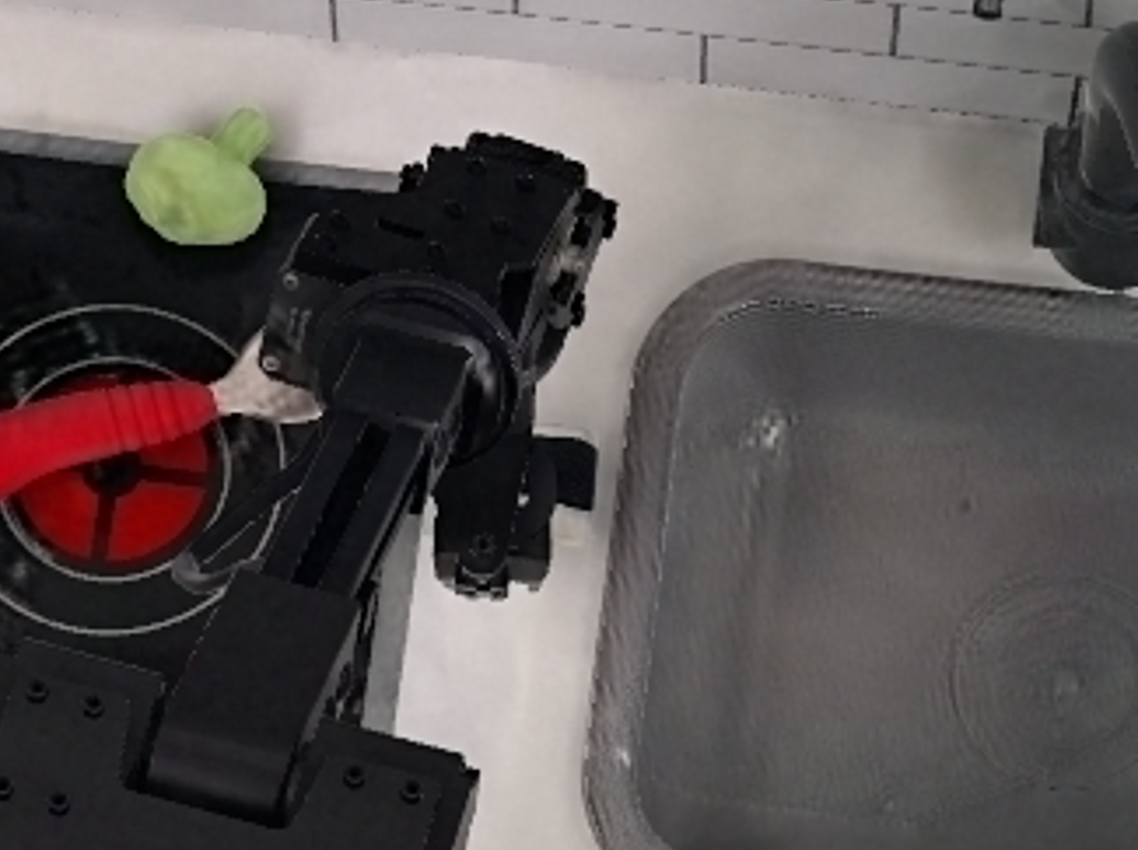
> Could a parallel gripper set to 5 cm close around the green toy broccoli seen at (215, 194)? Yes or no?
Yes
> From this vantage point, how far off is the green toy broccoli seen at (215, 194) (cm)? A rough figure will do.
189 cm
